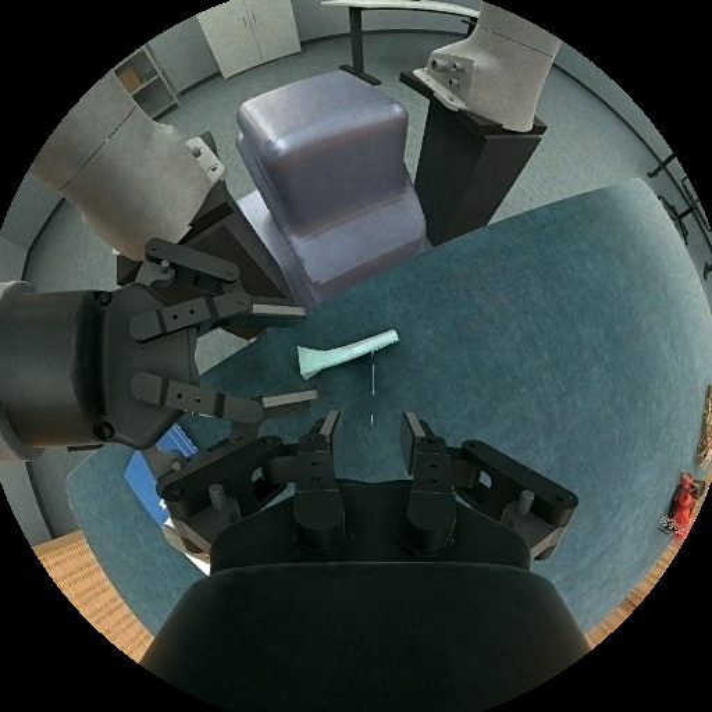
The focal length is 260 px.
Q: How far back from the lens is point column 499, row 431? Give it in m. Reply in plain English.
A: The distance between the lens and point column 499, row 431 is 0.190 m.
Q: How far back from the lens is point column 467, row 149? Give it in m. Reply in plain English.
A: The distance between the lens and point column 467, row 149 is 0.284 m.
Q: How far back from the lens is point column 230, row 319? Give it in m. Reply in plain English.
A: The distance between the lens and point column 230, row 319 is 0.141 m.
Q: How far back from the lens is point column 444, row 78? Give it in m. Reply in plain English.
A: The distance between the lens and point column 444, row 78 is 0.215 m.
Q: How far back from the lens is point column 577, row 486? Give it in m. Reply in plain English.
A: The distance between the lens and point column 577, row 486 is 0.175 m.
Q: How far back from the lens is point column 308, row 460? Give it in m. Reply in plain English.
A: The distance between the lens and point column 308, row 460 is 0.081 m.
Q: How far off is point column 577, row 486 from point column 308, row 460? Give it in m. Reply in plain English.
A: The distance separating point column 308, row 460 and point column 577, row 486 is roughly 0.282 m.
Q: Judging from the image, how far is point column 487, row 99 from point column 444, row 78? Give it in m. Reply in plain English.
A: Point column 487, row 99 and point column 444, row 78 are 0.093 m apart.
